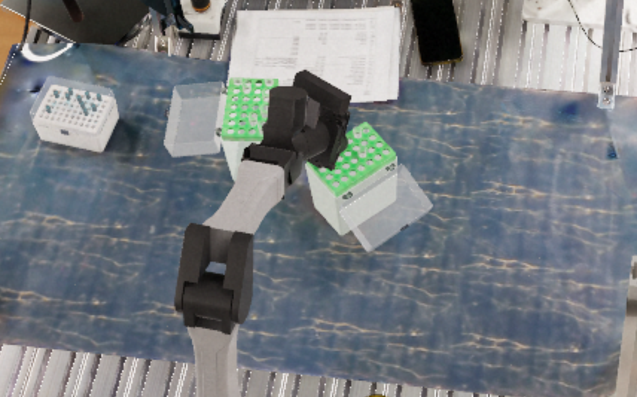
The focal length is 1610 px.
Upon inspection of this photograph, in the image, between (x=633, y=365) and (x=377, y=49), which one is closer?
(x=633, y=365)

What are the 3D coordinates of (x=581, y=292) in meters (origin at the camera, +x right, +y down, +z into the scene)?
(0.423, 0.152, 2.579)

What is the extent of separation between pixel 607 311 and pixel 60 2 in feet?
3.827

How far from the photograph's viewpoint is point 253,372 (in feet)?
8.377

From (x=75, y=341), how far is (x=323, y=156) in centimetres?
49.8

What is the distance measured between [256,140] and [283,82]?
0.245 metres

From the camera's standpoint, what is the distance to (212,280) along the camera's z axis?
2.189 meters

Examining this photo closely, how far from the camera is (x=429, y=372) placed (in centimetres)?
252.4

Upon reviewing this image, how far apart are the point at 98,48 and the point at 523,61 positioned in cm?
76.0

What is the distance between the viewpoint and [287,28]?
2.932 metres

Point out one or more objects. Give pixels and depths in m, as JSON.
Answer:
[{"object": "pipette tip holder", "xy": [372, 216], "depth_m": 2.604}, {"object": "white small tip box", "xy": [63, 113], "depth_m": 2.766}, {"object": "black phone", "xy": [444, 36], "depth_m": 2.885}]

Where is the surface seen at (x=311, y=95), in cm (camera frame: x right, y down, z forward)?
(-1.0, -15.5, 244.4)

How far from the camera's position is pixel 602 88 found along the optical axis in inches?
109.51

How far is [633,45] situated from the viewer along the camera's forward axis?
2.866 metres

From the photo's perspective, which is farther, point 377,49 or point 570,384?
point 377,49

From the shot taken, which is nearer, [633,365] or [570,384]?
[633,365]

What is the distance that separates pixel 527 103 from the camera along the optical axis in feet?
9.184

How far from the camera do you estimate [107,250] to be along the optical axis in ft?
8.865
